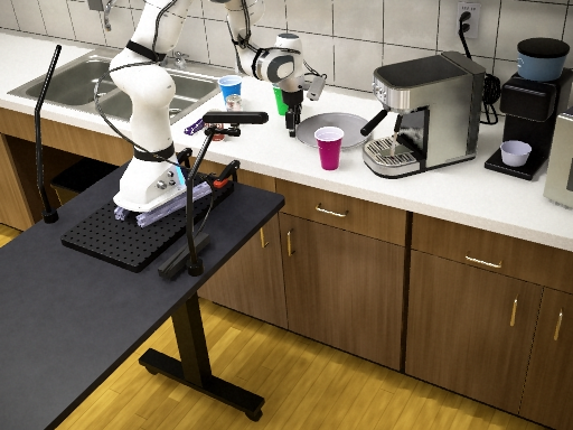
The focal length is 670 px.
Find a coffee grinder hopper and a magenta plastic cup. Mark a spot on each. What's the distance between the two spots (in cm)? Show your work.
Coffee grinder hopper: at (555, 48), depth ≈ 191.3 cm
Magenta plastic cup: at (327, 147), depth ≈ 205.1 cm
Offset across the image ≈ 69.5 cm
Depth offset = 205.1 − 191.3 = 13.8 cm
Straight-line distance = √(offset across the image² + depth offset²) = √(69.5² + 13.8²) = 70.9 cm
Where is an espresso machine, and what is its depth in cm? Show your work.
Pixel: (447, 82)
Edges: (417, 174), (429, 56)
Span in pixels = √((429 − 417)² + (174 − 56)²) = 119 px
Physical span ≈ 36.1 cm
Distance from the camera = focal length × physical span ÷ span in pixels = 670 × 36.1 ÷ 119 = 203.3 cm
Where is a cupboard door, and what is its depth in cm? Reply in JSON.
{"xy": [359, 281], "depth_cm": 227.3}
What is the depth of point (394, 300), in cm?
223.5
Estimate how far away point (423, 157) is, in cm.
205.2
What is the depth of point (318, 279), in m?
2.375
